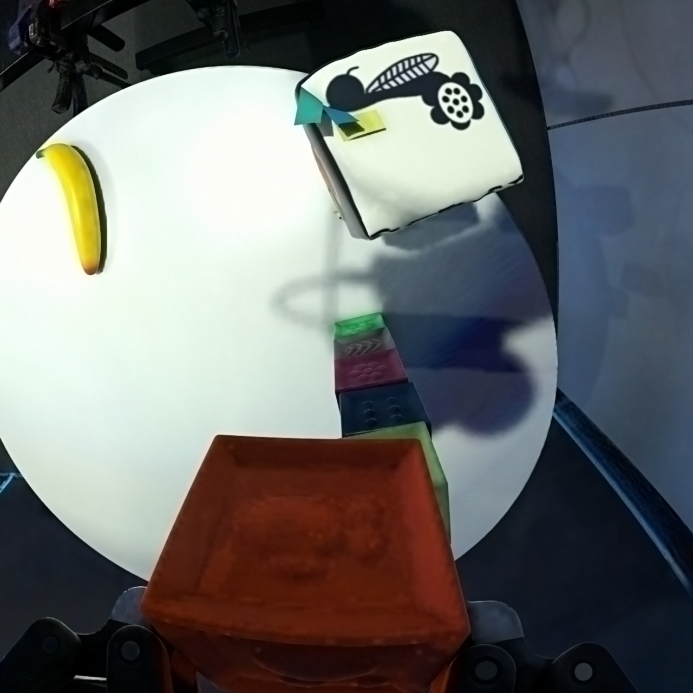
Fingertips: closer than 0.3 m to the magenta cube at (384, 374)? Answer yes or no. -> Yes.
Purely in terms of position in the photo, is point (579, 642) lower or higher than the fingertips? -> Lower.
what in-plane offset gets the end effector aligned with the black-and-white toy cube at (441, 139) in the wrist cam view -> 0.047 m to the right, 0.110 m up.
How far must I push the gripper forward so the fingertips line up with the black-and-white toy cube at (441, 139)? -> 0.085 m.
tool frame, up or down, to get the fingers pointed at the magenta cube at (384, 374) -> Down.
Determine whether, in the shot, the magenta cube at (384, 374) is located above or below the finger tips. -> Above.
